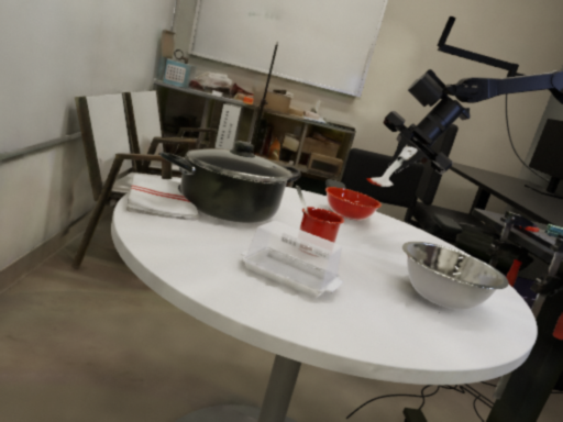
How distant is the silver bowl located at (439, 279) from pixel (32, 159)?

165.7 cm

Estimate the camera's range to the white cloth located at (161, 203).

97.7 cm

How far away does pixel (407, 340) sit from the point where this was shot?

71.9 cm

